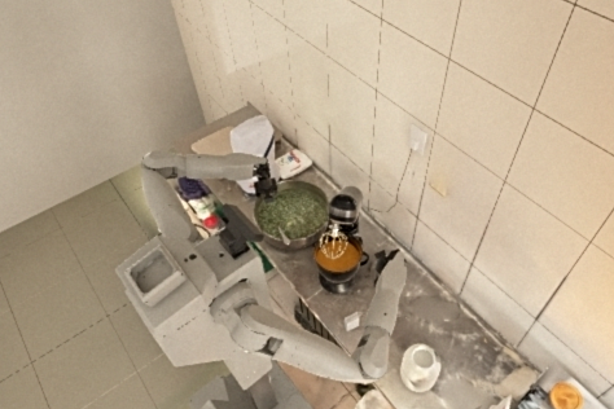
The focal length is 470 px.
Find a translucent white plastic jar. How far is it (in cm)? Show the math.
Position in the image: (422, 375)
Edge pixels: (420, 344), (420, 391)
Apparent size = 391 − 344 = 47 px
Actual size ≈ 20.2 cm
Distance = focal length × actual size / apparent size = 470 × 20.2 / 47 = 202.0 cm
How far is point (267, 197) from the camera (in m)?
2.099
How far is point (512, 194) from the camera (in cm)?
162.4
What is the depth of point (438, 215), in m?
2.048
